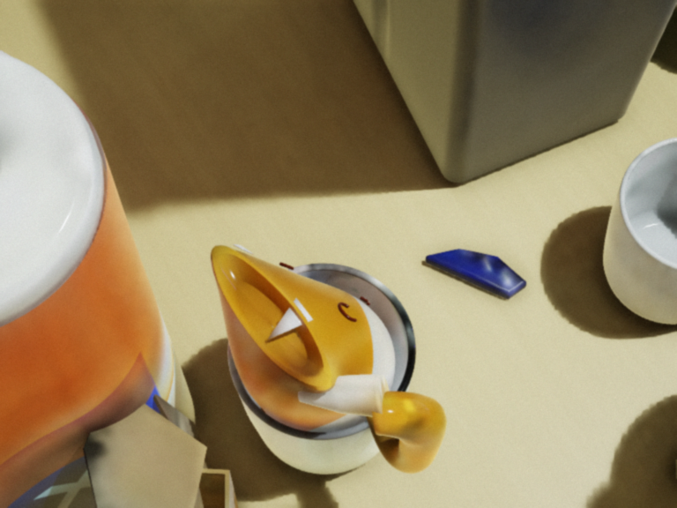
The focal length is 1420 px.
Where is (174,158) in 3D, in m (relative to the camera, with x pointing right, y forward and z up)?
(-0.094, 0.813, 0.055)

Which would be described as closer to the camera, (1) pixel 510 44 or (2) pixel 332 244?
(1) pixel 510 44

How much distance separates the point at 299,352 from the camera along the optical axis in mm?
600

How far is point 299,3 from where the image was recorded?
855 millimetres

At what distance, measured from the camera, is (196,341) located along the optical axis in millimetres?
767

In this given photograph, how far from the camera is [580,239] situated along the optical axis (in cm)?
78.8

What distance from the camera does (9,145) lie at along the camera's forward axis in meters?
0.482

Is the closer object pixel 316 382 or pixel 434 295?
pixel 316 382

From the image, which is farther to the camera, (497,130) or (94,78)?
(94,78)

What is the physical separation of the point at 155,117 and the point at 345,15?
5.11 inches

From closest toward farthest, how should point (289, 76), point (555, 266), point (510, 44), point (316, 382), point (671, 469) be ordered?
point (316, 382) < point (510, 44) < point (671, 469) < point (555, 266) < point (289, 76)

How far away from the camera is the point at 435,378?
0.756m

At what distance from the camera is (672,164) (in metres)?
0.739

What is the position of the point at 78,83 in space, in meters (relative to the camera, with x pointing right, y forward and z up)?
(-0.152, 0.835, 0.100)

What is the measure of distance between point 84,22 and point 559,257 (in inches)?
12.42

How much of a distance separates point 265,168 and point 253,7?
0.110 m

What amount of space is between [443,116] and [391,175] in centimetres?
7.6

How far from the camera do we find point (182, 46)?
2.769ft

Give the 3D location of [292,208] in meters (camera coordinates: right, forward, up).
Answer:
(-0.026, 0.799, 0.025)

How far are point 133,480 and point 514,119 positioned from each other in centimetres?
28.7

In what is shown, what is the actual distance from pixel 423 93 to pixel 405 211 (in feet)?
0.234

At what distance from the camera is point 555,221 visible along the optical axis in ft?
2.600

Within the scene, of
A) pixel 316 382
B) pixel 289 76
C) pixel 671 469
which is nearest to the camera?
pixel 316 382
